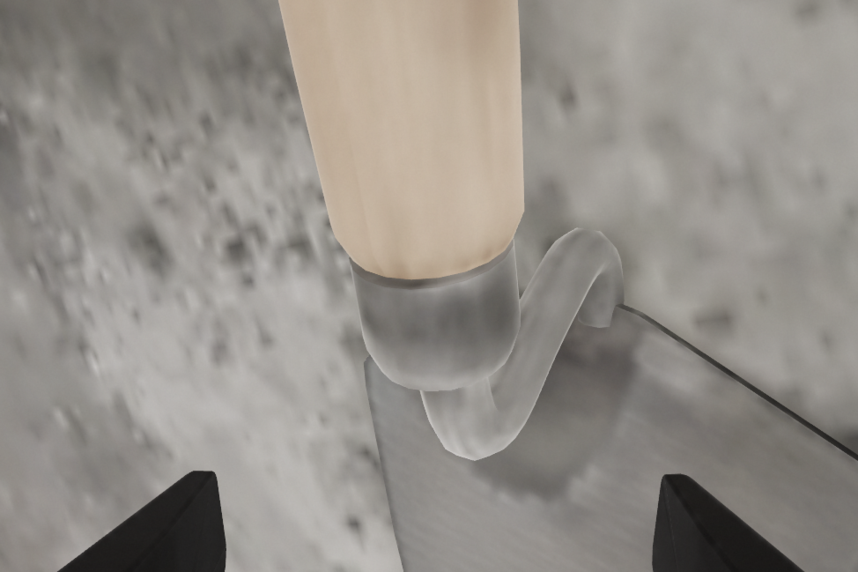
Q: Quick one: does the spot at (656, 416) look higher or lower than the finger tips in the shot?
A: Higher
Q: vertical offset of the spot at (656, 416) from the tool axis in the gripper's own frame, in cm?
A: Down 3.1 cm
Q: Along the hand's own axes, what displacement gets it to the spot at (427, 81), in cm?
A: Left 0.1 cm, then up 5.1 cm, then forward 1.0 cm
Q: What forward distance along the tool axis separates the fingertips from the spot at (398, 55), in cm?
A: 0.9 cm
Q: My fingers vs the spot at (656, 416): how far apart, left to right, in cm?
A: Right 4.1 cm
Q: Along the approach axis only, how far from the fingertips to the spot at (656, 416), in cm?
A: 6.0 cm
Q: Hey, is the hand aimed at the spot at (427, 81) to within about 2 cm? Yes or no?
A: No
